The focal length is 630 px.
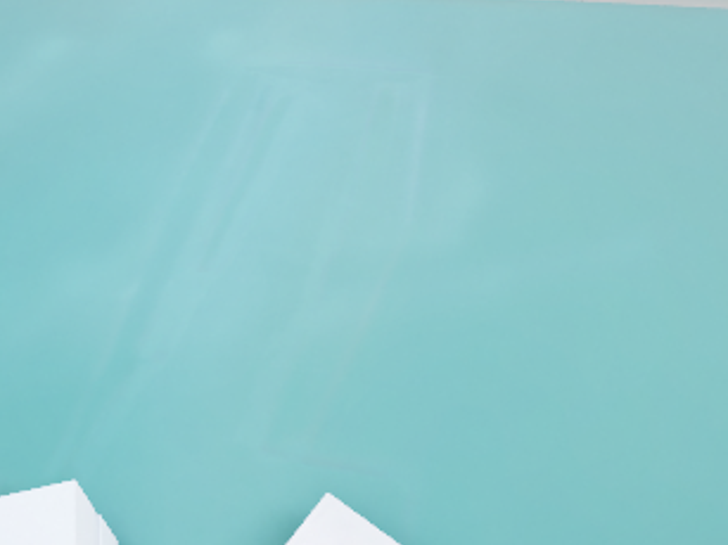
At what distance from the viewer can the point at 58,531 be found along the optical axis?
217 millimetres

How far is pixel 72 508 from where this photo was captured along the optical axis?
0.223 metres

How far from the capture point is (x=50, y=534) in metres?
0.216

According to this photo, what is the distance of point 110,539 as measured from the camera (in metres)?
0.260
